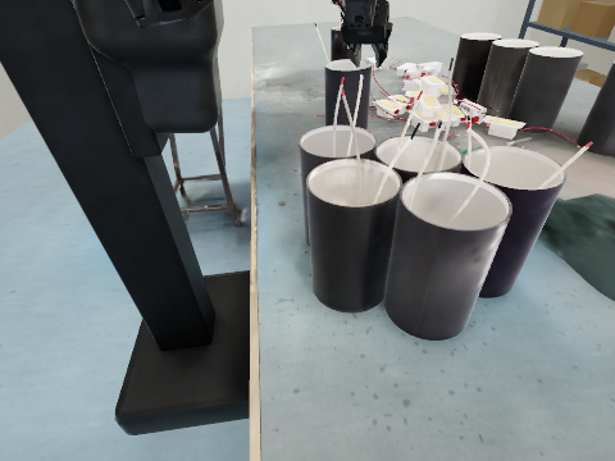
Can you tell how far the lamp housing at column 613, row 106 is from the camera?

683 millimeters

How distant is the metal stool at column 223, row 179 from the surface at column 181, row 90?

1264 millimeters

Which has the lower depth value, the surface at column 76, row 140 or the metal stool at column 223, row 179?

the surface at column 76, row 140

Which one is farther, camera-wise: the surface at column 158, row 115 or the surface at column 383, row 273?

the surface at column 158, row 115

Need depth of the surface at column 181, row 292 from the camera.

1004 millimeters

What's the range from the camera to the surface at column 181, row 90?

646 millimeters

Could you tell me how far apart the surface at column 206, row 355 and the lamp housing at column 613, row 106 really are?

1245 millimeters

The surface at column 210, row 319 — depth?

1198 millimeters

